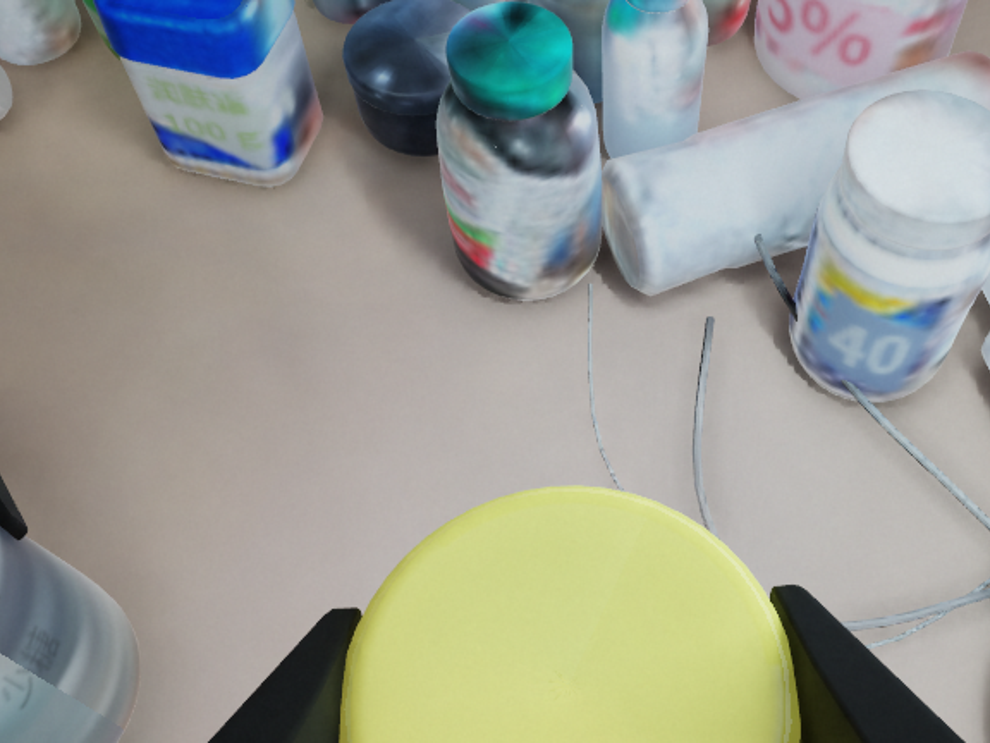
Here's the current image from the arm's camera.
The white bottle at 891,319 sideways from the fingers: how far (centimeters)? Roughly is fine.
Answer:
11 centimeters to the right
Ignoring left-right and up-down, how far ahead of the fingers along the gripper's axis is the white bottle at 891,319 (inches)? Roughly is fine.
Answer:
About 9 inches
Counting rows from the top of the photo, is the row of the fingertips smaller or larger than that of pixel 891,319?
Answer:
Larger
